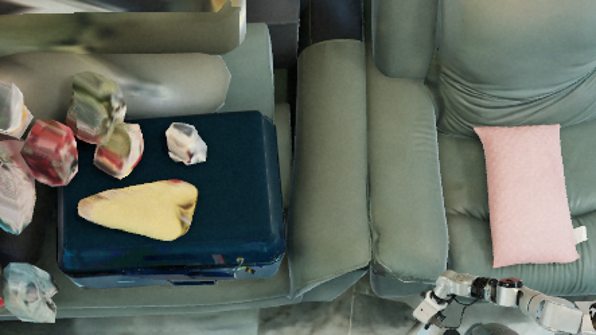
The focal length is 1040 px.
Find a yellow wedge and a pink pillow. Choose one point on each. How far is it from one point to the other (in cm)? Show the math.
Yellow wedge: at (135, 207), depth ≈ 286.4 cm
Pink pillow: at (536, 234), depth ≈ 309.6 cm
Offset across the image ≈ 116.9 cm
Depth offset = 309.6 - 286.4 = 23.2 cm
Distance = √(offset across the image² + depth offset²) = √(116.9² + 23.2²) = 119.2 cm
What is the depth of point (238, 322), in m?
3.602
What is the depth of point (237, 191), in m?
2.904
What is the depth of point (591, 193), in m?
3.226
